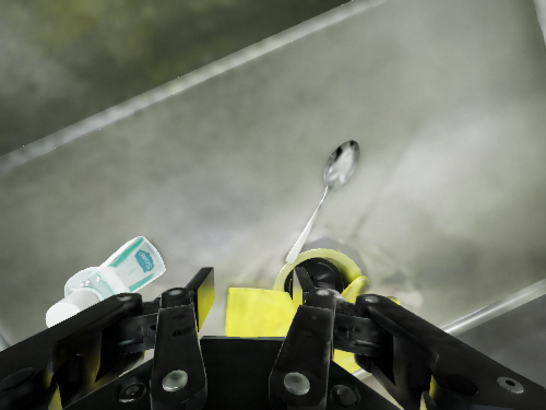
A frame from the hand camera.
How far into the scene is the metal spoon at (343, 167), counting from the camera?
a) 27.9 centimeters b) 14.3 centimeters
a

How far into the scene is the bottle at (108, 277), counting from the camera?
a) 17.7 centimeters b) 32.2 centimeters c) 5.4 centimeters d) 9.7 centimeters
a

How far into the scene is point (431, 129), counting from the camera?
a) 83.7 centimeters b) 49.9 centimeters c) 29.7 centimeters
c

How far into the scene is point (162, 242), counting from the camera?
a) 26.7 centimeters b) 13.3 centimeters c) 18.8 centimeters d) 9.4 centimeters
a

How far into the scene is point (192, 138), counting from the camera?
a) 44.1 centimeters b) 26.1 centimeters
b

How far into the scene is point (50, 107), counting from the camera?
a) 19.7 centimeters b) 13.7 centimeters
a

